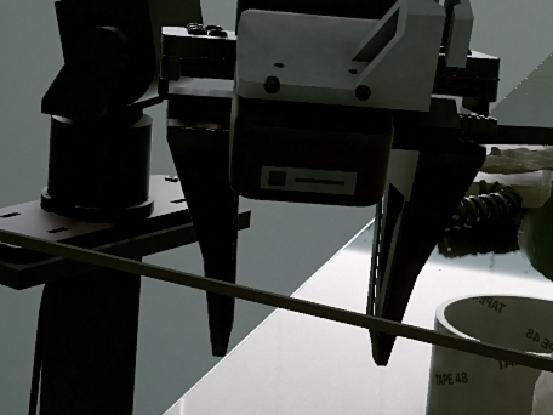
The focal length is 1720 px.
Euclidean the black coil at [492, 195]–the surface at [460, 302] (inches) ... 11.8
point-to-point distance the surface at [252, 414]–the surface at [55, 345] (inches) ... 16.4
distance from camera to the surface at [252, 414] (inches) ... 27.5
